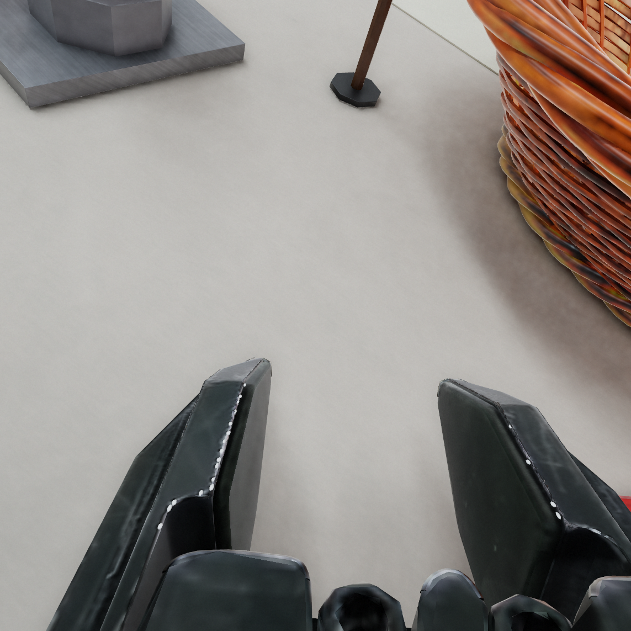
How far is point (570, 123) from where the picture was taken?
12.8cm
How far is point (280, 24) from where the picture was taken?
26.6cm
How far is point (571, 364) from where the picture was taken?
17.8cm
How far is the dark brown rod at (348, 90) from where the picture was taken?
23.9cm
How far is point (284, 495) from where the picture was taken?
12.5cm
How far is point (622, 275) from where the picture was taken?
17.9cm
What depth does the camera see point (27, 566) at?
10.4cm
